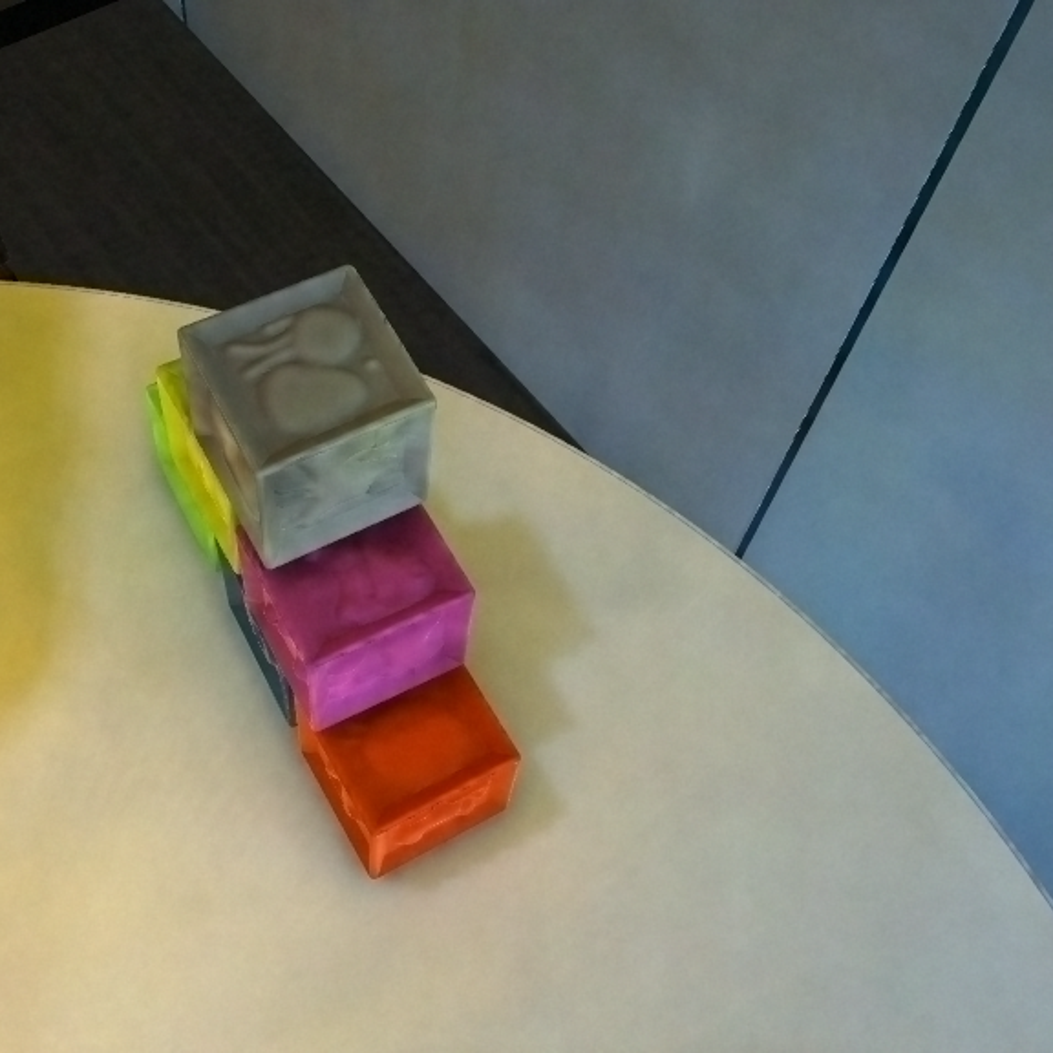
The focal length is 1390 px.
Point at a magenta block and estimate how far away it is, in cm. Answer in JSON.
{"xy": [404, 629], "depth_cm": 41.1}
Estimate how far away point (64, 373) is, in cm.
56.2
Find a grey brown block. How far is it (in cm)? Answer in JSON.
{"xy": [313, 406], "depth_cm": 37.4}
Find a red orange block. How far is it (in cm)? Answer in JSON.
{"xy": [419, 785], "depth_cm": 43.7}
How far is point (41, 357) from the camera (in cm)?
56.5
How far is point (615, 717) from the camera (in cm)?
51.0
